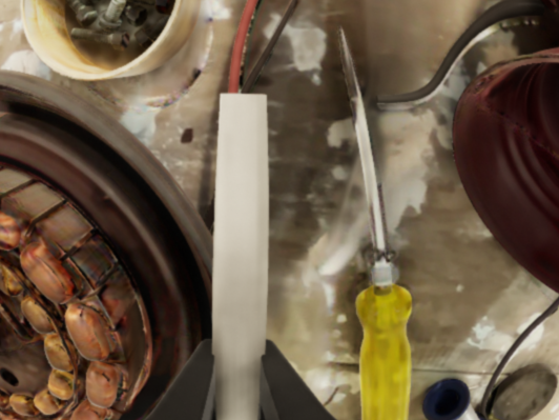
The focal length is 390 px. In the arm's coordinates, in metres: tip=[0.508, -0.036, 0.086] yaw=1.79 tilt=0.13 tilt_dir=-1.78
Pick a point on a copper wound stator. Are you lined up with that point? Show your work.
Copper wound stator: at (20, 336)
Spot straight below the gripper: (257, 227)
Gap right in the image ≈ -0.083 m
Gap up in the image ≈ -0.023 m
Image right, in the arm's axes = (cos(yaw), sin(yaw)) = (cos(1.79), sin(1.79)) = (-0.217, 0.976)
Image up, in the arm's axes = (-sin(yaw), cos(yaw)) = (-0.976, -0.217)
Move = gap right * image right + gap up * image up = -0.083 * (-0.217, 0.976) + (-0.023) * (-0.976, -0.217) = (0.040, -0.076) m
Target = tip + move = (0.508, -0.036) + (0.040, -0.076) = (0.548, -0.112) m
Length of the move = sqrt(0.040^2 + (-0.076)^2) = 0.086 m
Lined up (within 0.02 m)? 0.086 >= 0.02, so no
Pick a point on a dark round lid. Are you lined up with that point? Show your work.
Dark round lid: at (518, 398)
Spot straight below the gripper: (257, 227)
Gap right in the image ≈ 0.164 m
Gap up in the image ≈ -0.102 m
Image right, in the arm's axes = (cos(yaw), sin(yaw)) = (cos(1.79), sin(1.79)) = (-0.217, 0.976)
Image up, in the arm's axes = (-sin(yaw), cos(yaw)) = (-0.976, -0.217)
Move = gap right * image right + gap up * image up = 0.164 * (-0.217, 0.976) + (-0.102) * (-0.976, -0.217) = (0.064, 0.182) m
Target = tip + move = (0.508, -0.036) + (0.064, 0.182) = (0.572, 0.146) m
Length of the move = sqrt(0.064^2 + 0.182^2) = 0.193 m
Lined up (within 0.02 m)? 0.193 >= 0.02, so no
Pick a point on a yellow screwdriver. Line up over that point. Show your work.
Yellow screwdriver: at (389, 357)
Spot straight below the gripper: (257, 227)
Gap right in the image ≈ 0.059 m
Gap up in the image ≈ -0.048 m
Image right, in the arm's axes = (cos(yaw), sin(yaw)) = (cos(1.79), sin(1.79)) = (-0.217, 0.976)
Image up, in the arm's axes = (-sin(yaw), cos(yaw)) = (-0.976, -0.217)
Move = gap right * image right + gap up * image up = 0.059 * (-0.217, 0.976) + (-0.048) * (-0.976, -0.217) = (0.034, 0.068) m
Target = tip + move = (0.508, -0.036) + (0.034, 0.068) = (0.542, 0.032) m
Length of the move = sqrt(0.034^2 + 0.068^2) = 0.076 m
Lined up before the move (within 0.02 m)? 0.076 >= 0.02, so no
